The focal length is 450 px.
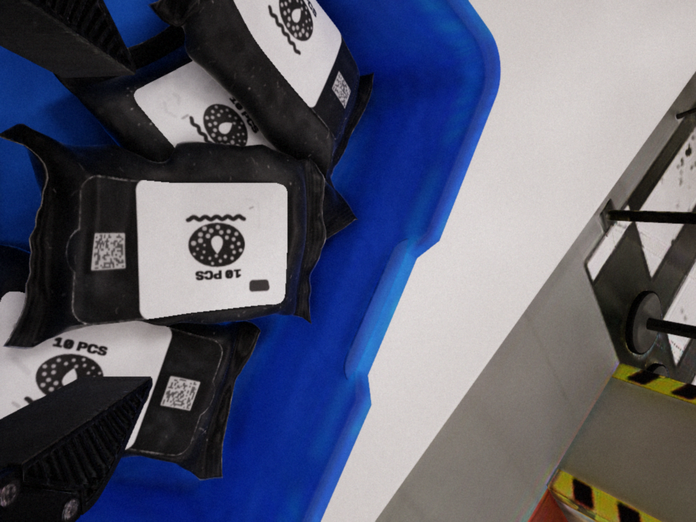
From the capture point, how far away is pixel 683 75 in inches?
22.17

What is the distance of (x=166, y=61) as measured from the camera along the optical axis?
20.4cm

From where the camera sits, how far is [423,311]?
1.157ft

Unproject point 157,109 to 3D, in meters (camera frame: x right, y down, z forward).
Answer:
(-0.082, -0.065, 0.195)

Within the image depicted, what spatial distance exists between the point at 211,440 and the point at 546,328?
6.117 ft

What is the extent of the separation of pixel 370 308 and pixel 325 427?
0.206ft

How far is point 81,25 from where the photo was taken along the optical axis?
127 millimetres

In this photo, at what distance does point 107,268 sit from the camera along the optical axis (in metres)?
0.170

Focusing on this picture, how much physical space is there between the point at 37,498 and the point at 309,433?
0.452ft

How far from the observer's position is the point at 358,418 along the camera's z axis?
222 mm

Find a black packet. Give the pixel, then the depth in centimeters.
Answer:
(234, 230), 19.7 centimeters

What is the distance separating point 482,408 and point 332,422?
5.298 feet

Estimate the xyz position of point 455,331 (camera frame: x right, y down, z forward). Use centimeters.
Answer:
(9.0, 5.8, 37.8)

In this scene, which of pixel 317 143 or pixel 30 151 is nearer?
pixel 30 151

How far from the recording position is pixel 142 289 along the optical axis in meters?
0.180

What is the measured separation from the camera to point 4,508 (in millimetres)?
97

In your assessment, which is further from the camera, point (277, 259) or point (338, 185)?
point (338, 185)

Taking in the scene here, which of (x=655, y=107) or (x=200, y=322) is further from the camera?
(x=655, y=107)
